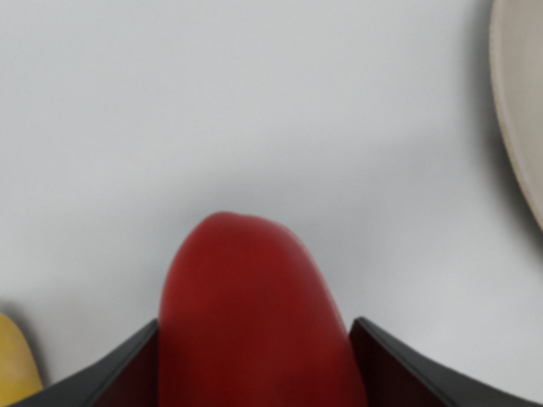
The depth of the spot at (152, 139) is 8.2 in.
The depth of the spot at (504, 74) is 6.6 in.
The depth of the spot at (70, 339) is 8.1 in.
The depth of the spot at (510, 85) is 6.7 in.
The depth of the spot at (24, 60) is 9.0 in.
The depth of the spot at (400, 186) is 7.3 in.
